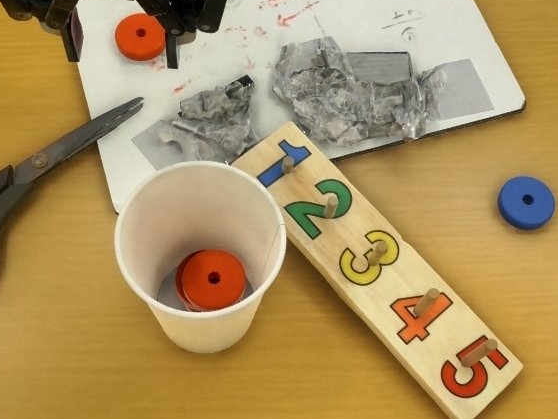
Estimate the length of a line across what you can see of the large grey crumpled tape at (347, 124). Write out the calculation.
Physical size ≈ 11.3 cm
Opposite edges: (275, 79), (429, 117)
Size in pixels = sqrt((429 - 275)^2 + (117 - 79)^2) = 159 px
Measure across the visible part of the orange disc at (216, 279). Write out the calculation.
Physical size ≈ 3.7 cm
Opposite edges: (183, 285), (244, 275)
Size in pixels = sqrt((244 - 183)^2 + (285 - 275)^2) = 62 px
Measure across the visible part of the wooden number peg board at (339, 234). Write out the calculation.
Physical size ≈ 21.4 cm
Opposite edges: (256, 146), (493, 398)
Size in pixels = sqrt((493 - 256)^2 + (398 - 146)^2) = 346 px
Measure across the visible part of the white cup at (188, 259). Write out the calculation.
Physical size ≈ 9.1 cm
Opposite edges: (157, 318), (238, 169)
Size in pixels = sqrt((238 - 157)^2 + (318 - 169)^2) = 170 px
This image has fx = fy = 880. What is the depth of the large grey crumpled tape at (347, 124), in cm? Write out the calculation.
Distance = focal length * physical size / size in pixels = 880 * 11.3 / 159 = 62.5 cm
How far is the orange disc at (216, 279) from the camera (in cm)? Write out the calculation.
Distance = focal length * physical size / size in pixels = 880 * 3.7 / 62 = 52.5 cm
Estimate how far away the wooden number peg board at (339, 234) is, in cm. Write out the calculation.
Distance = focal length * physical size / size in pixels = 880 * 21.4 / 346 = 54.4 cm
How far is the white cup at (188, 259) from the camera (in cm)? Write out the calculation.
Distance = focal length * physical size / size in pixels = 880 * 9.1 / 170 = 47.1 cm
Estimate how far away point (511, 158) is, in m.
0.618
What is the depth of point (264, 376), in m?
0.532
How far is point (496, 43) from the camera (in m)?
0.668
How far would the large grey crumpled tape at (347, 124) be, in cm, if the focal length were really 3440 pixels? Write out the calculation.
Distance = focal length * physical size / size in pixels = 3440 * 11.3 / 159 = 244.5 cm
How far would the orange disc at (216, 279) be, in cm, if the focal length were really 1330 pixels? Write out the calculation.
Distance = focal length * physical size / size in pixels = 1330 * 3.7 / 62 = 79.4 cm
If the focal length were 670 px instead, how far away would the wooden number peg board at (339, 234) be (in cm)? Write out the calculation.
Distance = focal length * physical size / size in pixels = 670 * 21.4 / 346 = 41.4 cm
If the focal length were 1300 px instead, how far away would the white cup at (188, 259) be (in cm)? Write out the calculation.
Distance = focal length * physical size / size in pixels = 1300 * 9.1 / 170 = 69.6 cm
